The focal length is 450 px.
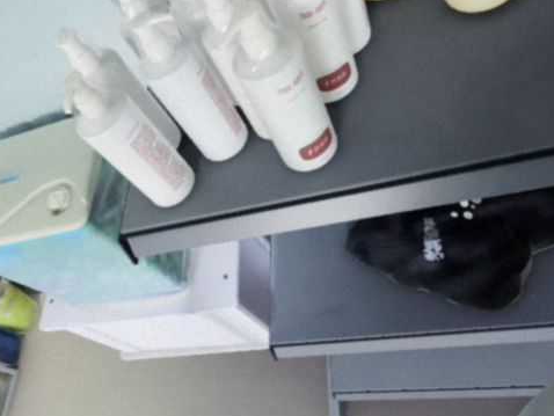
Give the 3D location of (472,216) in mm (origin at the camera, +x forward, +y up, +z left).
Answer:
(769, -14, -312)

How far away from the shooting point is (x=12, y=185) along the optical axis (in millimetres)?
828

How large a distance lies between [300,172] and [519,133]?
7.55 inches

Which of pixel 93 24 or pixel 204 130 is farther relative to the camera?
pixel 93 24

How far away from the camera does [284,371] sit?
153.3 centimetres

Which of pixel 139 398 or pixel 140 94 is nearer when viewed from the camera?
pixel 140 94

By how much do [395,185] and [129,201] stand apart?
305mm

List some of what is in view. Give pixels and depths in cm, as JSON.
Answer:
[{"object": "white pump bottle", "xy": [109, 134], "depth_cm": 39.8}]

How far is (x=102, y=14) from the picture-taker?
73.9 centimetres

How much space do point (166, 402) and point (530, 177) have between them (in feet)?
5.088

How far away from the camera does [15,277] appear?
971 millimetres

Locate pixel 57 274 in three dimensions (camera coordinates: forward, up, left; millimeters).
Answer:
(952, -147, 489)

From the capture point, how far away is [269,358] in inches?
61.86

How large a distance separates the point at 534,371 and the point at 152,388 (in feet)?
4.076

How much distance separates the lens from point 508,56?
0.451 m

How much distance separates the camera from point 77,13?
2.408 ft

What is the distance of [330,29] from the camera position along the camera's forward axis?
1.395 feet

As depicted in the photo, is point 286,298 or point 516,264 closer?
point 516,264
